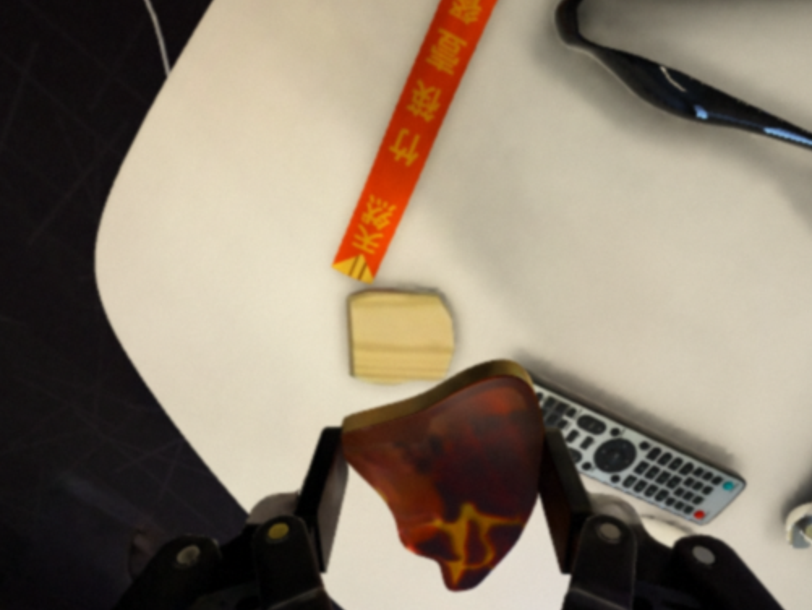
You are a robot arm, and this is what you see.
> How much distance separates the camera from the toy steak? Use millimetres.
149 millimeters
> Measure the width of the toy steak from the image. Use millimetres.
55 millimeters
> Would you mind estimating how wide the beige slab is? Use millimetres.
69 millimeters
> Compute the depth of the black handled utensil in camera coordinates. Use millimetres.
366 millimeters
